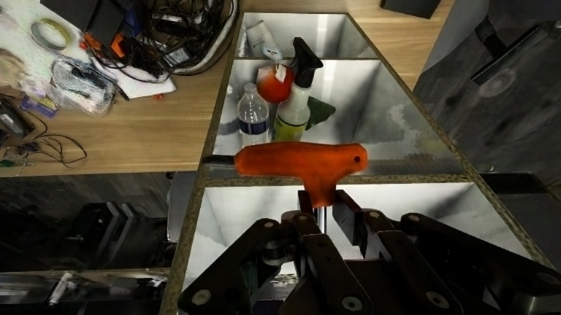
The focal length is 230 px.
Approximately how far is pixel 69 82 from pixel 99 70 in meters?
0.125

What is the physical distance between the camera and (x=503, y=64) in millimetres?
840

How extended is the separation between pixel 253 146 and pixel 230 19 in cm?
64.1

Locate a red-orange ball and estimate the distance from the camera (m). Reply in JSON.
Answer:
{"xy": [275, 84], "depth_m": 0.411}

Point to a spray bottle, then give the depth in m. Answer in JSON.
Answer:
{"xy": [291, 125], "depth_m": 0.459}

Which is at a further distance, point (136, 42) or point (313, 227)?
point (136, 42)

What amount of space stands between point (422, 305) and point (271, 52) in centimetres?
45.3

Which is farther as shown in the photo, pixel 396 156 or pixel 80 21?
pixel 80 21

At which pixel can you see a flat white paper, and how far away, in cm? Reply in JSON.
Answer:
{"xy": [134, 84], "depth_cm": 79.6}

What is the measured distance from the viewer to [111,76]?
0.769 meters

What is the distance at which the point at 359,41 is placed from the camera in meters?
0.556

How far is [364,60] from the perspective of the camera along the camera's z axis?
1.480 feet

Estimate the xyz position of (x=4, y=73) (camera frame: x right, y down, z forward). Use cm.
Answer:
(-89.0, -27.2, 74.1)

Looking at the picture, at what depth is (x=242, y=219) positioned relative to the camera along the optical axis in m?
0.288

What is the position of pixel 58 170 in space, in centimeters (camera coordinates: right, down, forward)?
(-106.9, 6.2, 111.0)

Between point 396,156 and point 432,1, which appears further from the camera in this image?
point 432,1

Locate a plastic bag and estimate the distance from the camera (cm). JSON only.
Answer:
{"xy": [86, 82], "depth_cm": 76.8}

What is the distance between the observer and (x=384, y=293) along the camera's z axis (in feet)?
0.251

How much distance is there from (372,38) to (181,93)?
2.206 ft

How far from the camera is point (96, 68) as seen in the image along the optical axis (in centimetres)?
75.7

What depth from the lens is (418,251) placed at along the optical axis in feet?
0.286
